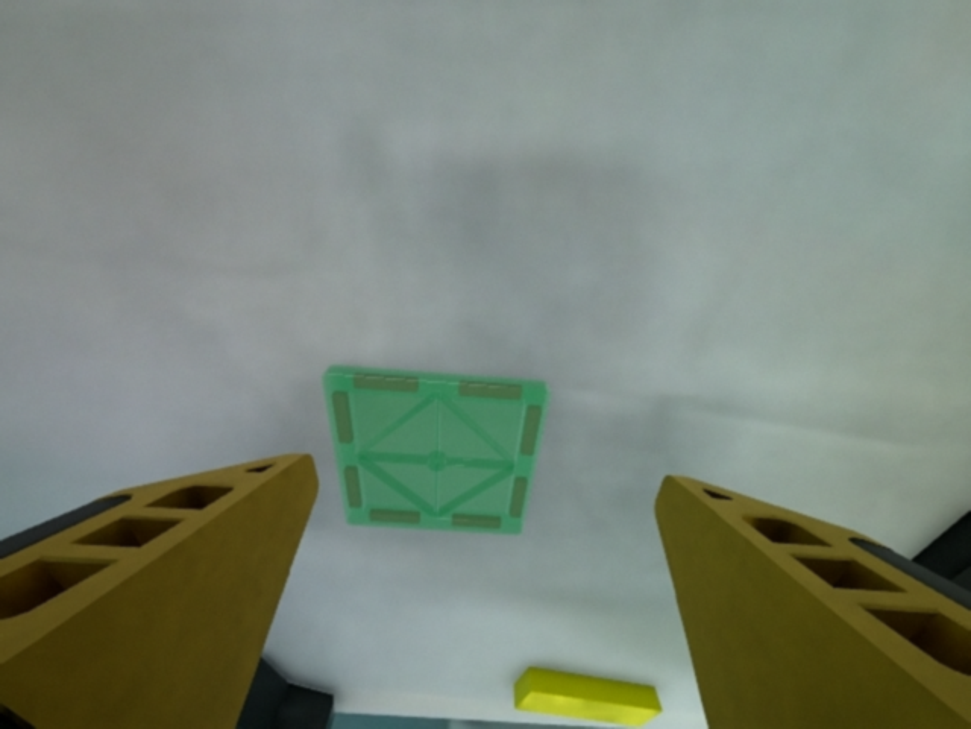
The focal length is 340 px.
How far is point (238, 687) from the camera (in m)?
0.067
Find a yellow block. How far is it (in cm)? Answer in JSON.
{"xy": [610, 693], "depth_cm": 21.8}
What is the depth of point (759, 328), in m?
0.107
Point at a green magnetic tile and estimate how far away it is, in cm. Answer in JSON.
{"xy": [454, 456], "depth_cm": 12.4}
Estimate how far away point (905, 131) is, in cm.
8.2
